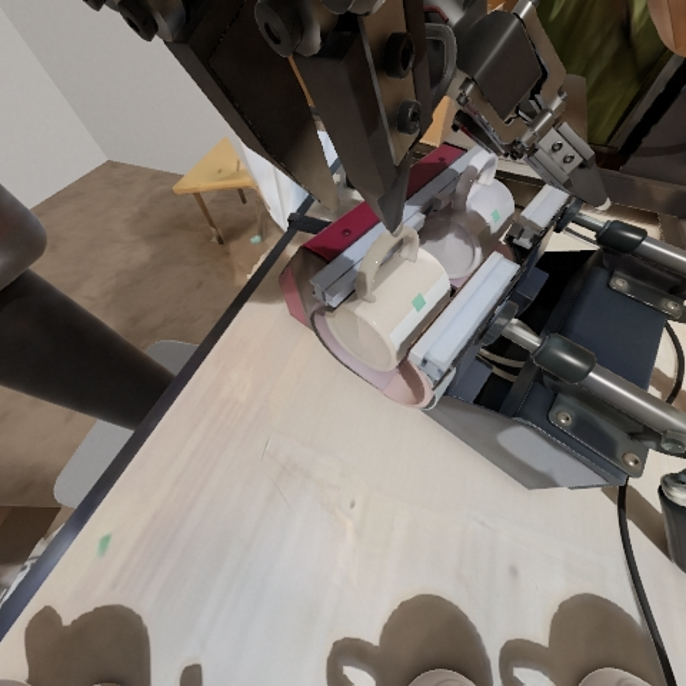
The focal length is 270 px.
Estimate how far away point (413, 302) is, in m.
0.231
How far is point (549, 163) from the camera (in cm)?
16.5
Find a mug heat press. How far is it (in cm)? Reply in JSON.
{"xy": [549, 359], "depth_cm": 17.6}
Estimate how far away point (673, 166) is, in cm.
41.9
